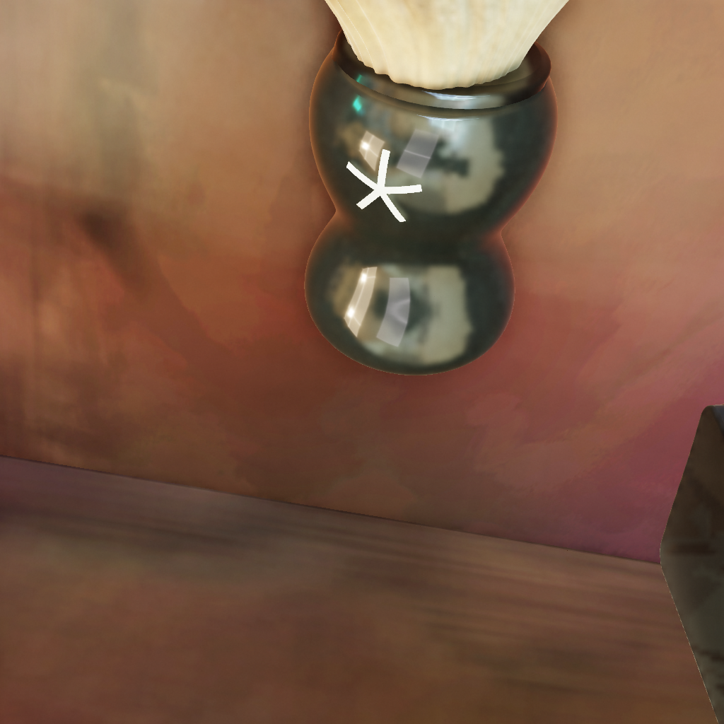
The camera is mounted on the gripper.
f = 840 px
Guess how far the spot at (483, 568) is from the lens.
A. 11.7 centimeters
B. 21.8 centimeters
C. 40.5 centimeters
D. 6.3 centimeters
B.

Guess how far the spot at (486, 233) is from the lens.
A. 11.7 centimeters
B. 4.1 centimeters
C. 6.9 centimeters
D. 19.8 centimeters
A.

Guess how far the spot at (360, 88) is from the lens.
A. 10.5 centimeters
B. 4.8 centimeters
A.

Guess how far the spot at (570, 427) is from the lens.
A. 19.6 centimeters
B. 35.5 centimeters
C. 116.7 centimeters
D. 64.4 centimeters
A.

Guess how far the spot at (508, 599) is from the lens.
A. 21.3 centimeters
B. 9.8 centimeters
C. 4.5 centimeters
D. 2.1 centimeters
A.

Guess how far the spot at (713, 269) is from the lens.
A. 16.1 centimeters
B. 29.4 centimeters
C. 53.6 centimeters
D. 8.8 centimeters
A.

